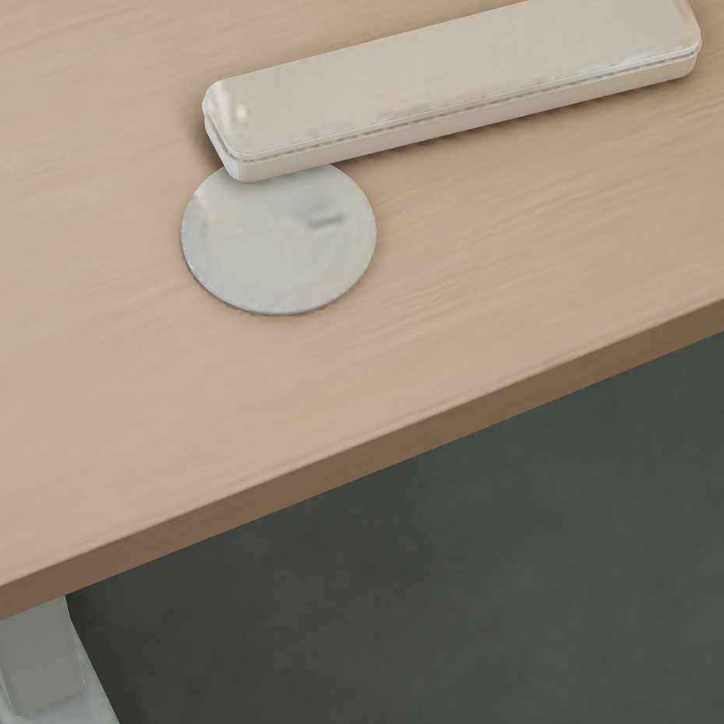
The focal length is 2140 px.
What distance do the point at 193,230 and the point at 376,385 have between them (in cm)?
8.6

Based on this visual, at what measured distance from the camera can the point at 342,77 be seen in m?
0.75

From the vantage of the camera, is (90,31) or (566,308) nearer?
(566,308)

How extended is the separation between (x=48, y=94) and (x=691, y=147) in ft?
0.75

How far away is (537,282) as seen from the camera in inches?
28.72

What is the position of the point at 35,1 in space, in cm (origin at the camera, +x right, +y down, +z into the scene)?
(-12.0, -13.2, 78.8)

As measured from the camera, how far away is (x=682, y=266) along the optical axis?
734 mm

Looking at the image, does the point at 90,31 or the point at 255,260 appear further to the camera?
the point at 90,31

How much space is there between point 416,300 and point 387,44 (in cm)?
9.7

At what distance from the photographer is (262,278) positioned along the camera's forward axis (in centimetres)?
72.4

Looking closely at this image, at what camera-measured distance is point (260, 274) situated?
72.5 centimetres

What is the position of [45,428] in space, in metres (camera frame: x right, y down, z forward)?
(-0.103, 0.022, 0.696)

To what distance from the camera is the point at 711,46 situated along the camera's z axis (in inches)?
30.87

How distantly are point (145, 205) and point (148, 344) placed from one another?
0.186 feet

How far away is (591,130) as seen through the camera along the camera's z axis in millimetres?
763

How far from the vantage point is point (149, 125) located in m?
0.76

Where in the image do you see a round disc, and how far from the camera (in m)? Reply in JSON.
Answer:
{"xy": [243, 261], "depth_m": 0.728}
